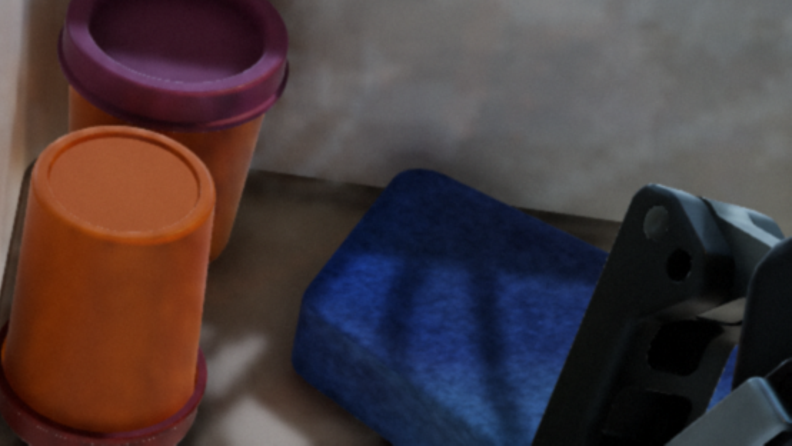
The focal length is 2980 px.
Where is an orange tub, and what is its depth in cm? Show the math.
Position in the image: (99, 202)
Endpoints: (92, 431), (127, 127)
Apparent size = √((127 − 92)² + (431 − 127)²) = 306 px
Physical size ≈ 6.1 cm
Distance = focal length × physical size / apparent size = 2980 × 6.1 / 306 = 59.4 cm
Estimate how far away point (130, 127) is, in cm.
59.3
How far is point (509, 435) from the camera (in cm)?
59.2
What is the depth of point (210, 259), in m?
0.65
